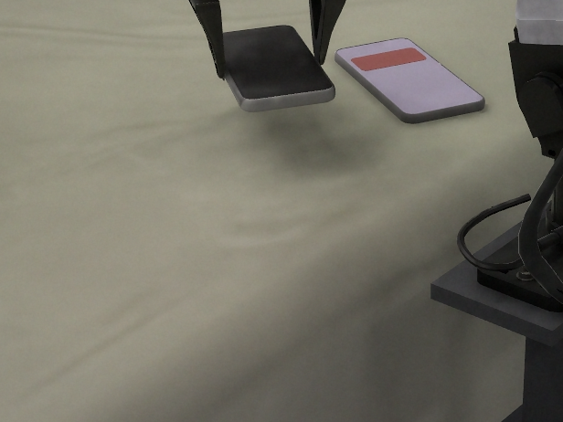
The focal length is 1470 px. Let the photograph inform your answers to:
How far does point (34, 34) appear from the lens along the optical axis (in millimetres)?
1440

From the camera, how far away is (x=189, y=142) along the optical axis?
47.56 inches

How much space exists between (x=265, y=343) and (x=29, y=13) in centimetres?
64.3

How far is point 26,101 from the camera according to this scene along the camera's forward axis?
1294 millimetres

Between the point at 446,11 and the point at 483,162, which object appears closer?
the point at 483,162

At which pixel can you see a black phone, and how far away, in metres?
(281, 69), 1.171 metres

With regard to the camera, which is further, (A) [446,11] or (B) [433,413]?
(A) [446,11]

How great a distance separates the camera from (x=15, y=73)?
1352 millimetres

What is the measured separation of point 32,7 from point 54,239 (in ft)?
1.63

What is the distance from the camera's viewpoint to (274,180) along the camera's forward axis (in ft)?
3.75

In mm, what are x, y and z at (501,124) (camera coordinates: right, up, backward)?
(182, 71, -1214)

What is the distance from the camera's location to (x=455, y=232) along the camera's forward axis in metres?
1.10

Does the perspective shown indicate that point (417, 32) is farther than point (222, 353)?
Yes

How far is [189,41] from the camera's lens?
1404mm

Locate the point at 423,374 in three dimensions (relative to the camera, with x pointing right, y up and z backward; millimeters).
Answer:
(108, -124, -1119)

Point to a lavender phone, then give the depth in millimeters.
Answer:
[410, 68], 1303 millimeters

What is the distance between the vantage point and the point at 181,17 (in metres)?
1.46

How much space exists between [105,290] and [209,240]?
9.4 centimetres

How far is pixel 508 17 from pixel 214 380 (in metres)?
0.63
